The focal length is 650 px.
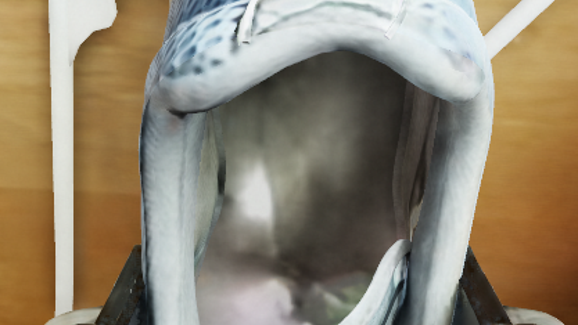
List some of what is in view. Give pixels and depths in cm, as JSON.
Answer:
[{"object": "white clothes hanger", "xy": [75, 7], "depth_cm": 22.0}]

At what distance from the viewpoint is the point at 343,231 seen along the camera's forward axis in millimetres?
233

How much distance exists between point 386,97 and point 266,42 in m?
0.103

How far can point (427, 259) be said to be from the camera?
0.148m

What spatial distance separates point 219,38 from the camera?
0.100 metres

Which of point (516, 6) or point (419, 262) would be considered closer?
point (419, 262)

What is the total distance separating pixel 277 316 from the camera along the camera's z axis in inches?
10.25

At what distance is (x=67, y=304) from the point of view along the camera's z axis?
0.300m

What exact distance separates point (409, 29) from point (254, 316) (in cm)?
18.3

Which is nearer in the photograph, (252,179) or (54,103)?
(252,179)

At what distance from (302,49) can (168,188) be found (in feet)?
0.163

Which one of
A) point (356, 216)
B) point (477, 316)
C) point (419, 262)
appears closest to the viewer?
point (477, 316)

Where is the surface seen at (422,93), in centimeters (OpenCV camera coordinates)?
(3.7, -1.9, 18.4)

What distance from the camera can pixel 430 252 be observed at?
0.147 meters

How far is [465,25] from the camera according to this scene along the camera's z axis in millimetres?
107

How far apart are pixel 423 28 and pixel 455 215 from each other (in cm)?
5.5

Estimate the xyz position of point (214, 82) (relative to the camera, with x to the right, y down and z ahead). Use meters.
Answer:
(-0.011, -0.012, 0.100)

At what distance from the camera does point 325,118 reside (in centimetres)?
20.1
